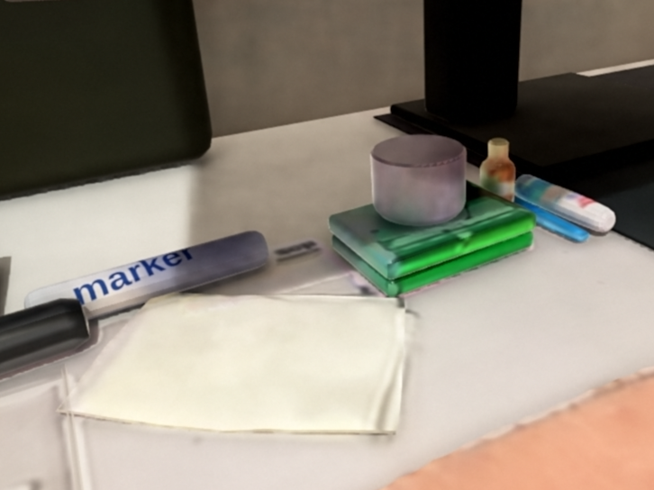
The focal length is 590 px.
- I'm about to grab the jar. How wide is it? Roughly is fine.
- The jar measures 4 cm across.
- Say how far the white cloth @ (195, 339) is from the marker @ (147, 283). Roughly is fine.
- The actual distance between the white cloth @ (195, 339) and the marker @ (147, 283) is close to 4 cm.
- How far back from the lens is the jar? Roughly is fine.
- From where the picture was taken, the jar is about 26 cm away.
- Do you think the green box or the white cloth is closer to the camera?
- Comparing the green box with the white cloth, the nearer to the camera is the white cloth.
